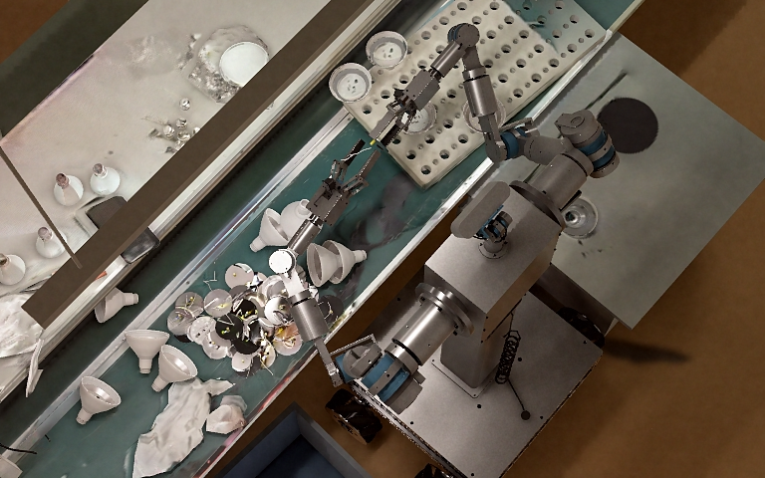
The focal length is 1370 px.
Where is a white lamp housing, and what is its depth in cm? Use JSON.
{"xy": [147, 344], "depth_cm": 358.8}
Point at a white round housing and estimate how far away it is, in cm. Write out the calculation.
Position in the image: (394, 51)
Endpoints: (372, 63), (401, 34)
Size in pixels = sqrt((401 - 372)**2 + (63 - 34)**2) = 41 px
True size ~ 11.6 cm
Depth = focal length * true size / size in pixels = 1370 * 11.6 / 41 = 387.6 cm
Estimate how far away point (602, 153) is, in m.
3.243
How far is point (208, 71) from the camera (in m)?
3.497
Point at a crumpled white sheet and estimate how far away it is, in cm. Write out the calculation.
Position in the image: (184, 435)
Endpoints: (158, 415), (201, 441)
Size in pixels = sqrt((201 - 158)**2 + (441 - 415)**2) = 50 px
True size ~ 13.4 cm
Depth = focal length * true size / size in pixels = 1370 * 13.4 / 50 = 367.2 cm
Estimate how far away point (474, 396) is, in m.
4.017
